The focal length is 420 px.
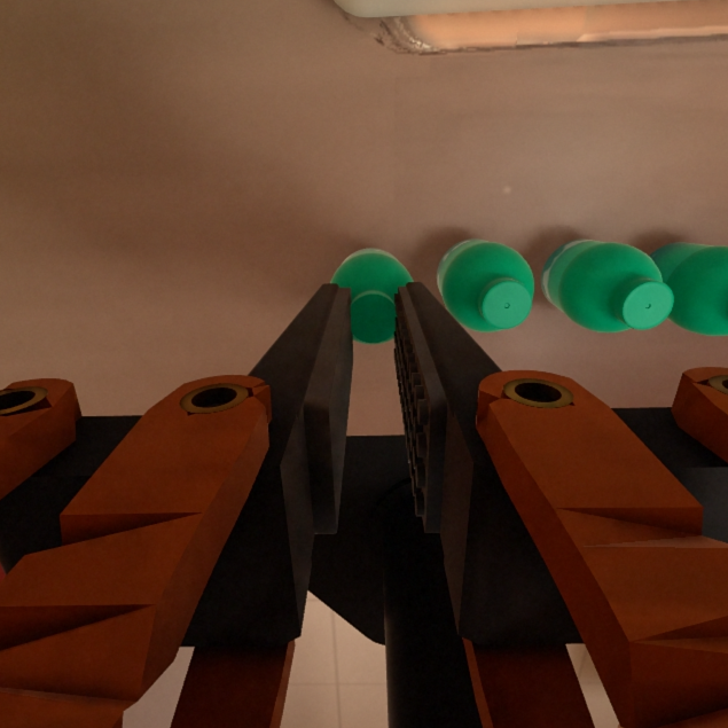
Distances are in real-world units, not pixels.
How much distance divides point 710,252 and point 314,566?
2.143 ft

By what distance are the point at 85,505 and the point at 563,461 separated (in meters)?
0.031

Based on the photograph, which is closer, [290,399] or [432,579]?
[290,399]

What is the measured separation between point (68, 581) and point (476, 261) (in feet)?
0.358

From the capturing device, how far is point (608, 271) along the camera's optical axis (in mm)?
111

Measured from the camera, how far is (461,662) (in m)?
0.362

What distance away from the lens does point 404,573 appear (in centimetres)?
47.3

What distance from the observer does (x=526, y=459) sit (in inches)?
1.14

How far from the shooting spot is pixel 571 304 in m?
0.121

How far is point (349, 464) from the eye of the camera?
0.573m

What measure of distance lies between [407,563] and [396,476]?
0.405 ft

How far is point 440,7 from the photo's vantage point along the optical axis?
0.111m

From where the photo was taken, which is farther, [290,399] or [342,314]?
[342,314]

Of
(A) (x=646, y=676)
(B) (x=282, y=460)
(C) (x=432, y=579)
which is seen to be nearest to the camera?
(A) (x=646, y=676)

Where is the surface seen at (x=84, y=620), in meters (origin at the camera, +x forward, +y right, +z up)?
(0.020, -0.013, -0.012)

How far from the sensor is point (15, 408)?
0.124 ft

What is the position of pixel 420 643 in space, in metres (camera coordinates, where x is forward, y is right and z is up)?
(0.392, 0.053, -0.261)
